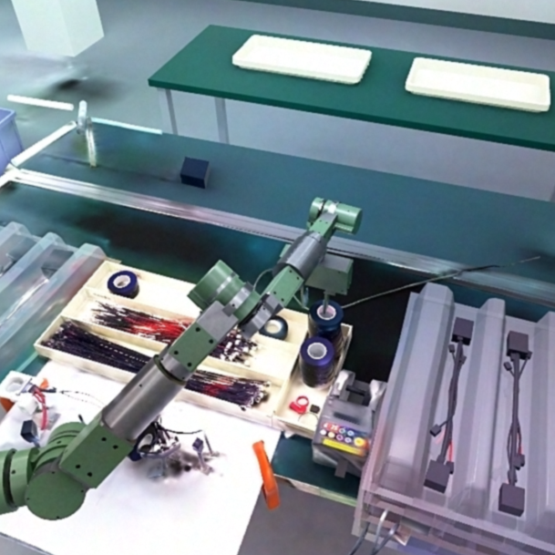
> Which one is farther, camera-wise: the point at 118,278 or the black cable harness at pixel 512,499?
point at 118,278
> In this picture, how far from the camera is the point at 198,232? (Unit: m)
1.76
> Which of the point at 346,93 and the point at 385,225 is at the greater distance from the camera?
point at 346,93
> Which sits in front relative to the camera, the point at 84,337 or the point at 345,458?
point at 345,458
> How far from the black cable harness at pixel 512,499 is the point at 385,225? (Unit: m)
1.22
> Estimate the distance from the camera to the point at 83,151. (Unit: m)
2.40
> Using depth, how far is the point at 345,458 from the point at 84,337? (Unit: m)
0.71
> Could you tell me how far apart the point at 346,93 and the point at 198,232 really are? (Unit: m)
1.04
